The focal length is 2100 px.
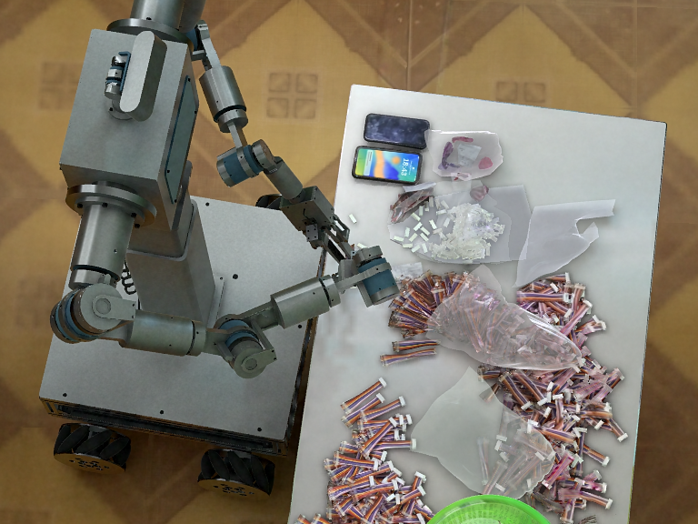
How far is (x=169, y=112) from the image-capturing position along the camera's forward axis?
3785mm

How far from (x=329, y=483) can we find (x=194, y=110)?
85.2 cm

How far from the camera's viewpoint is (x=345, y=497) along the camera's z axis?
4.319 meters

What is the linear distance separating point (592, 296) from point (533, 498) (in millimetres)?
460

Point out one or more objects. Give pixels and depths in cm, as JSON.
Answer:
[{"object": "empty translucent bag", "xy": [545, 229], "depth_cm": 449.8}, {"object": "black phone", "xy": [378, 123], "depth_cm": 459.4}, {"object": "clear plastic bag", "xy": [456, 418], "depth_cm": 431.9}]

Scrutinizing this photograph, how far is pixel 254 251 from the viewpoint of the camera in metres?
4.982

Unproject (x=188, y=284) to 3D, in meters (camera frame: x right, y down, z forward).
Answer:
(-0.347, 0.048, 4.536)

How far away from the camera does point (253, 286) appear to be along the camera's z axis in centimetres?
495.4

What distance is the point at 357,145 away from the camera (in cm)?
458.8

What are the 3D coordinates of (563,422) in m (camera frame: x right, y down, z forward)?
(0.443, 0.332, 4.345)

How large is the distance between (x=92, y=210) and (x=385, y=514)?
96.4 cm

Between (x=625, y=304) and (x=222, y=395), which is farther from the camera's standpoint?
(x=222, y=395)

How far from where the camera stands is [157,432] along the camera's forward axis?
5.000 meters

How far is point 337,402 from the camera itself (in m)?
4.402

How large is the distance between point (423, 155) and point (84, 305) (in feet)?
3.740

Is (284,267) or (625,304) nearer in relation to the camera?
(625,304)

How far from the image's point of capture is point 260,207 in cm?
501.7
